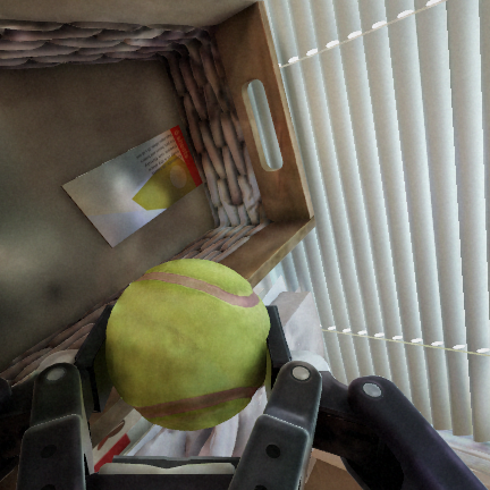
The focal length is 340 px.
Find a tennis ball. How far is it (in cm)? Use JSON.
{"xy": [165, 370], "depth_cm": 10.1}
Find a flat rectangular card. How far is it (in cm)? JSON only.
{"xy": [115, 184], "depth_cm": 27.4}
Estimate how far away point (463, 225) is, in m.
0.295
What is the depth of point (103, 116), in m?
0.270
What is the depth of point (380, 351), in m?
0.405
